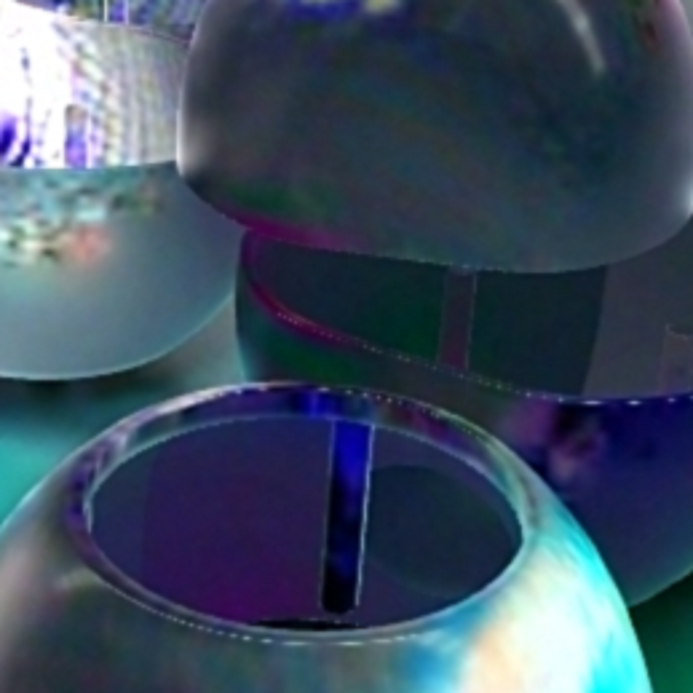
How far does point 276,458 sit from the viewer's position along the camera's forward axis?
188 millimetres

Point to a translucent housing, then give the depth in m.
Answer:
[49,145], 0.291 m

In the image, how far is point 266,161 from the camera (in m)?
0.204

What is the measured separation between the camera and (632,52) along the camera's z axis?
0.202 metres

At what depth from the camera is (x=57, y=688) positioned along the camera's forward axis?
14.0cm

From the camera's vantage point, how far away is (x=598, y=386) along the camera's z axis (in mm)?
241

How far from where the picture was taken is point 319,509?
195 millimetres

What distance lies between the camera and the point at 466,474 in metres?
0.181

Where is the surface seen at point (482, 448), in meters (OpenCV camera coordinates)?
(0.013, 0.010, 0.165)

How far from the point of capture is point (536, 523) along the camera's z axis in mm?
153
